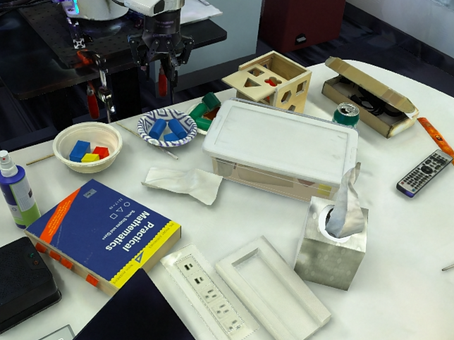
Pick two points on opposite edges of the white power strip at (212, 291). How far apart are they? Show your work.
Actual size ≈ 7.9 cm
Opposite edges: (192, 306), (224, 283)
Size in the image = √((224 - 192)² + (306 - 283)²) = 39 px
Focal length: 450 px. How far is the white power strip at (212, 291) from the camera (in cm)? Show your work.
Depth = focal length · actual size / size in the image = 450 · 7.9 / 39 = 91.2 cm
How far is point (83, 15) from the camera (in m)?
1.16
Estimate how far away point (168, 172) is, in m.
1.07
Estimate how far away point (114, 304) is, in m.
0.63
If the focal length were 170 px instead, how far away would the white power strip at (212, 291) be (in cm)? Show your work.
Depth = focal length · actual size / size in the image = 170 · 7.9 / 39 = 34.4 cm
